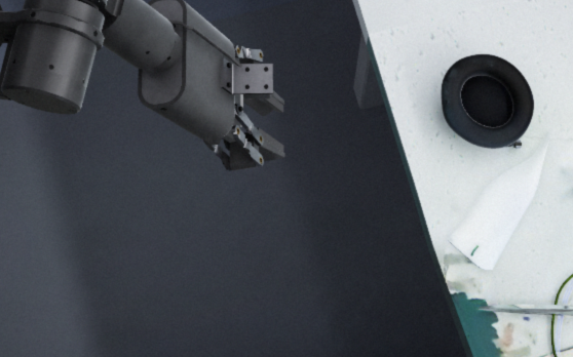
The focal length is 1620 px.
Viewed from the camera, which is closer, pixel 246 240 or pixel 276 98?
pixel 276 98

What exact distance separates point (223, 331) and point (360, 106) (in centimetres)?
40.1

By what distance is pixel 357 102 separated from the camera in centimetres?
244.9

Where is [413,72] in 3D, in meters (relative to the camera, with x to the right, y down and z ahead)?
(0.131, -0.110, 1.672)

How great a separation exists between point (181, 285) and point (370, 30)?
2.556ft

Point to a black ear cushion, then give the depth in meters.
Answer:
(495,120), 1.622 meters

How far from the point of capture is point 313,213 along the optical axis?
7.863 feet

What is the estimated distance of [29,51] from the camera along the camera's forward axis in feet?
3.802

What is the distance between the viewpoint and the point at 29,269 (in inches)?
93.05

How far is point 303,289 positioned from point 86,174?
367 millimetres

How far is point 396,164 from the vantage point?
242.3cm

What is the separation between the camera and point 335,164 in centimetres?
242.2

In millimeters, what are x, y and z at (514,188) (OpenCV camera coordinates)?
(229, 10, 1625)

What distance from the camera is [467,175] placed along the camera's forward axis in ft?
5.371

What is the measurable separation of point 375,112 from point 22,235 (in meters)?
0.559

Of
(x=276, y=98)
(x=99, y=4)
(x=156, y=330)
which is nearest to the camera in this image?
(x=99, y=4)

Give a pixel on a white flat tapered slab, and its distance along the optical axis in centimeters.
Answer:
[481, 231], 161.2 centimeters

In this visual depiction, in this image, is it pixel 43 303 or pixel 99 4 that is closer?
pixel 99 4

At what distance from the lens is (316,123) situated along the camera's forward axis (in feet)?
8.011

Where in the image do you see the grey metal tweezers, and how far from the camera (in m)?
[524,309], 1.583 m
